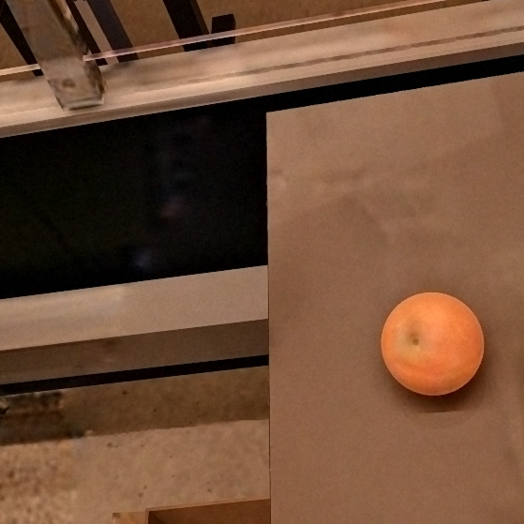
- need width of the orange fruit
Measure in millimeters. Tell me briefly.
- About 72mm.
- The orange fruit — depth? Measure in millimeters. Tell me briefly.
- 550mm.
